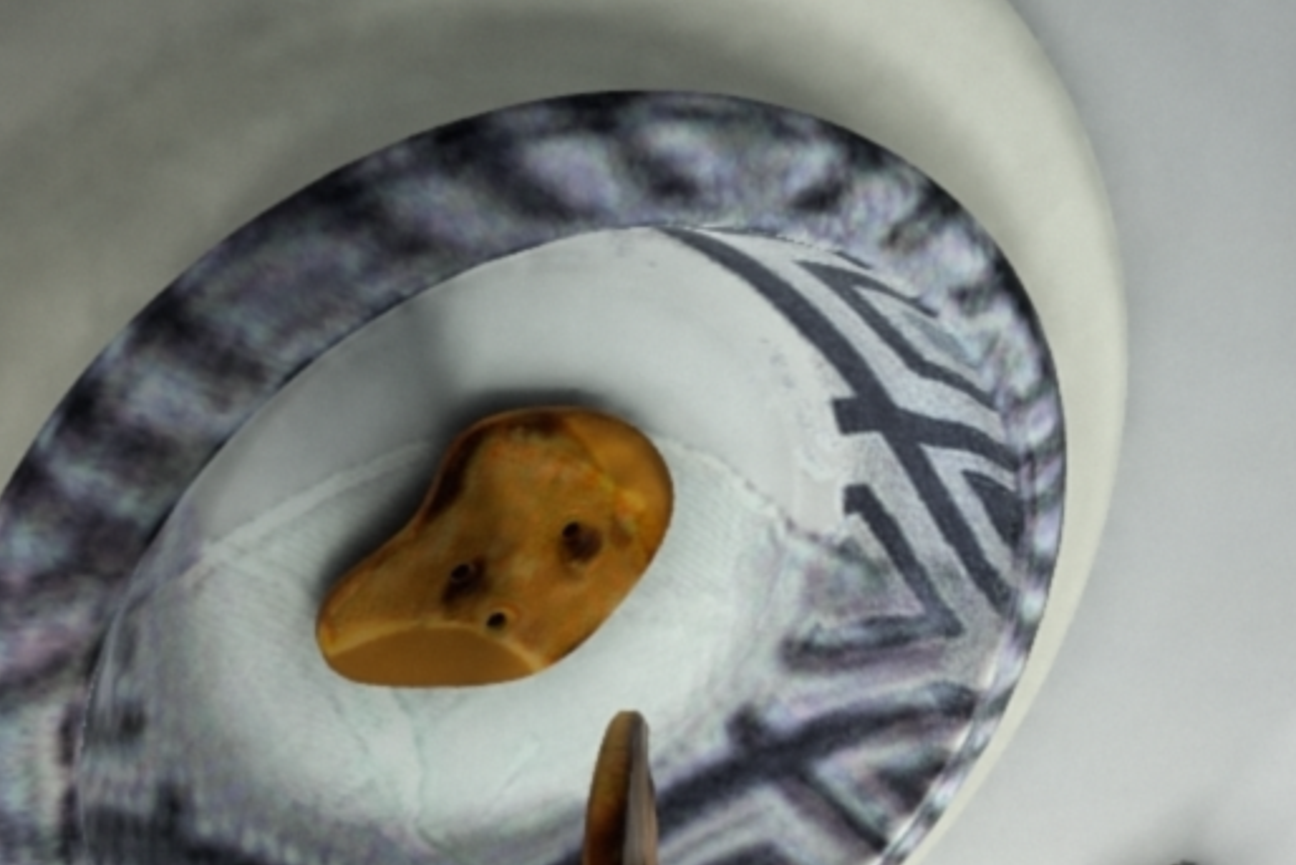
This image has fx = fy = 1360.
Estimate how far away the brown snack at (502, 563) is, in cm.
19.0
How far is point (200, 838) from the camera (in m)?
0.184
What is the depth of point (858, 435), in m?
0.209
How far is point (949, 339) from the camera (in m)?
0.174
